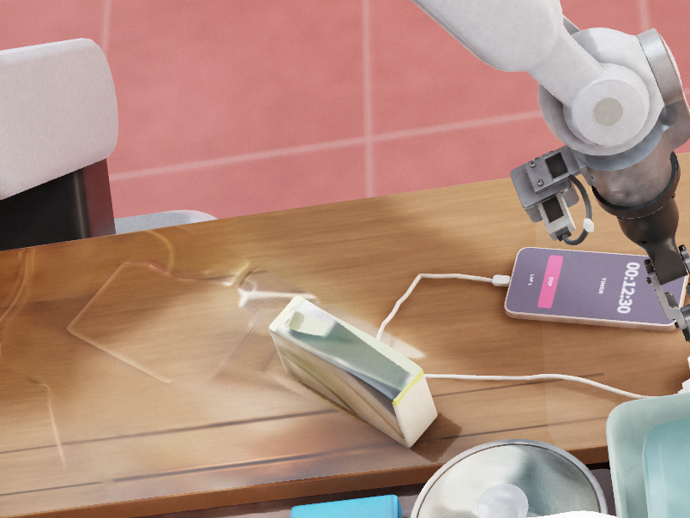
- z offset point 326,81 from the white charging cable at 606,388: 1.28 m.
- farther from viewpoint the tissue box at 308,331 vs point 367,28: Point 367,28.
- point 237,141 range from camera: 3.23 m.
